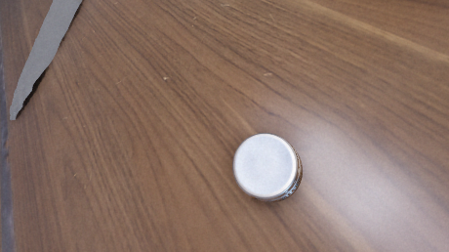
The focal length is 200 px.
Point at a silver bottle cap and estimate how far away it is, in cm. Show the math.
Position in the image: (265, 156)
Edges: (242, 142), (292, 193)
Span in pixels = √((292 - 242)² + (193 - 142)²) = 71 px
Physical span ≈ 3.9 cm
Distance = focal length × physical span / span in pixels = 200 × 3.9 / 71 = 11.0 cm
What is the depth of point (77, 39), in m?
0.31
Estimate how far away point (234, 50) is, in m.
0.18
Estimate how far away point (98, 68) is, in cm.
25.4
